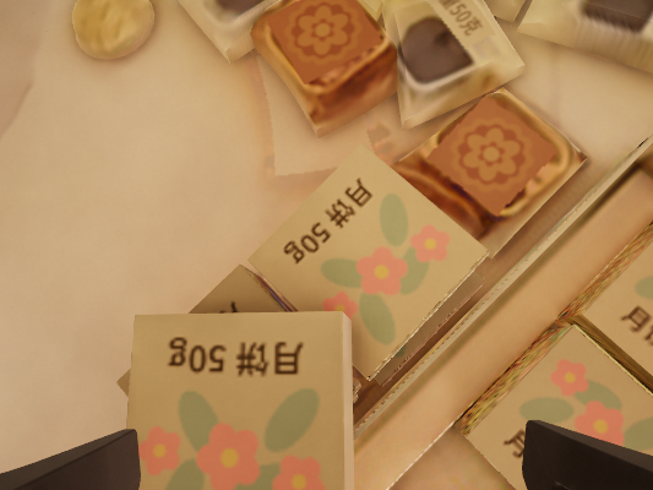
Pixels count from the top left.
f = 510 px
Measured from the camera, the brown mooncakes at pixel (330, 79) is 36.3 cm away.
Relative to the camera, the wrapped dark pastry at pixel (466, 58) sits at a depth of 35.4 cm.
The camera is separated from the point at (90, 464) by 9.4 cm.
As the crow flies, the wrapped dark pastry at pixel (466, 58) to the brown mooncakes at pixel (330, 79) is 9.5 cm.
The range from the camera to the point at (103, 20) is 41.4 cm.
